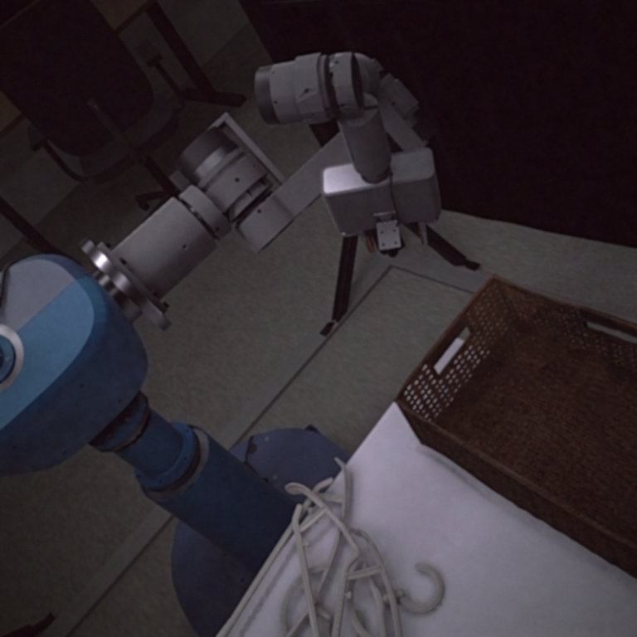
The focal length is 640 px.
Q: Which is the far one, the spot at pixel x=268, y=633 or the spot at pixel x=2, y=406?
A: spot at pixel x=268, y=633
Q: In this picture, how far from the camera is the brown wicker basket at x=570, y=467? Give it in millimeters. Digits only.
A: 871
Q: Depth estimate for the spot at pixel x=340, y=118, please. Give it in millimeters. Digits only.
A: 687
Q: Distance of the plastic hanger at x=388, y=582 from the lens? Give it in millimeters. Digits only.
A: 865
